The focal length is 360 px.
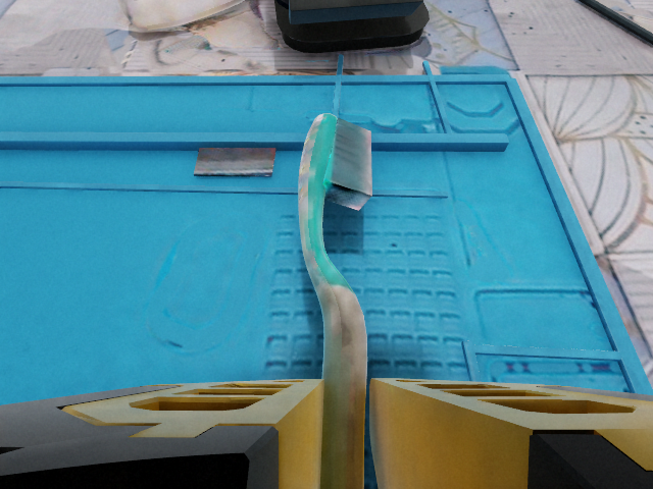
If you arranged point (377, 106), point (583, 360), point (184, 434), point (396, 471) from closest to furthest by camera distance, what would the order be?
point (184, 434), point (396, 471), point (583, 360), point (377, 106)

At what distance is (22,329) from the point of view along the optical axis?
11.8 cm

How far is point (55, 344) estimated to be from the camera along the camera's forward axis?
11.5cm

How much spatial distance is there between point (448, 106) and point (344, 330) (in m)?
0.139

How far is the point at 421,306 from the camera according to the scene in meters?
0.122

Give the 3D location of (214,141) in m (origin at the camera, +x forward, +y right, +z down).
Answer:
(0.156, -0.048, -0.044)

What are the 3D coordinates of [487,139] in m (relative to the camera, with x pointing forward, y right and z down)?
(0.156, 0.069, -0.045)

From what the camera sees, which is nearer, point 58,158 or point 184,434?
point 184,434

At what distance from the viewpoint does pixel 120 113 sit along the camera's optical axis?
6.80 inches

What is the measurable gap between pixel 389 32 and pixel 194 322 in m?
0.181

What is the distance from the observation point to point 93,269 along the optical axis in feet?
0.424

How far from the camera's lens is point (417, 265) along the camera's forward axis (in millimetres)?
130

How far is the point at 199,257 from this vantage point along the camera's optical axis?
13.2 centimetres

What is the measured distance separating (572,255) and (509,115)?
0.076m

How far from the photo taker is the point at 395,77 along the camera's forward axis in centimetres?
18.4

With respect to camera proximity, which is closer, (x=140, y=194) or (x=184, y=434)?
(x=184, y=434)

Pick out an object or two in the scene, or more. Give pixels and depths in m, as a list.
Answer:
- metal blade (241, 158): 0.155 m

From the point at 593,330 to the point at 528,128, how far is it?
93 millimetres
